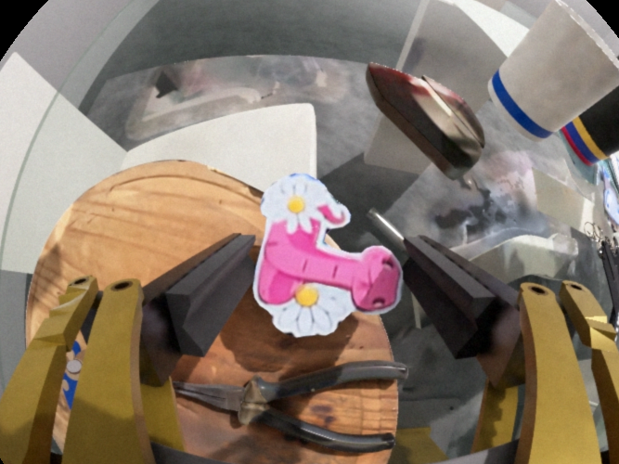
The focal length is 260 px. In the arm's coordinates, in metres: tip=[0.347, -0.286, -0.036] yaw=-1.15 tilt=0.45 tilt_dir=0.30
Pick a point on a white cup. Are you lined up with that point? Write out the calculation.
White cup: at (554, 96)
Going straight down, the gripper lands at: (325, 257)
Error right in the image ≈ 0.219 m
Error up in the image ≈ 0.153 m
Image right, in the arm's axes = (cos(yaw), sin(yaw)) = (cos(-1.15), sin(-1.15)) = (0.408, -0.913)
Image up, in the arm's axes = (-sin(yaw), cos(yaw)) = (0.913, 0.408)
Move = error right × image right + error up × image up = 0.219 × (0.408, -0.913) + 0.153 × (0.913, 0.408) = (0.229, -0.138) m
Target = tip + move = (0.347, -0.286) + (0.229, -0.138) = (0.576, -0.424) m
Distance to move = √(0.229² + (-0.138)²) = 0.267 m
Lined up (within 0.02 m)? 0.267 ≥ 0.02, so no
